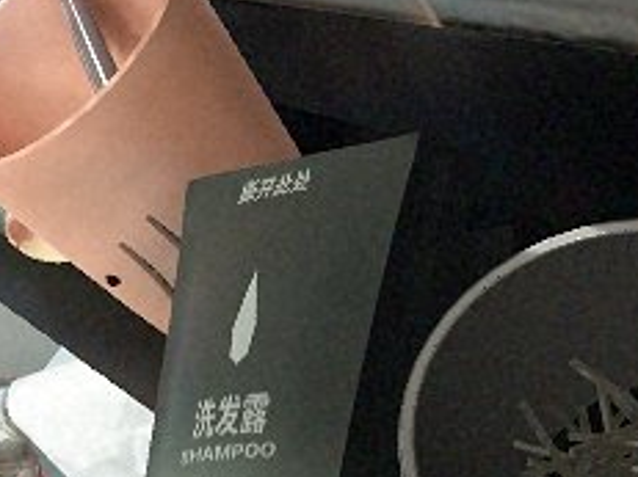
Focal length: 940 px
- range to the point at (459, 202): 8.3 in
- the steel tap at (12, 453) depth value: 18.4 in
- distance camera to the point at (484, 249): 8.6 in
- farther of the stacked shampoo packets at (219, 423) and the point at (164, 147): The point at (164, 147)
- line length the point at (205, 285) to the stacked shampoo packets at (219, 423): 1.4 in
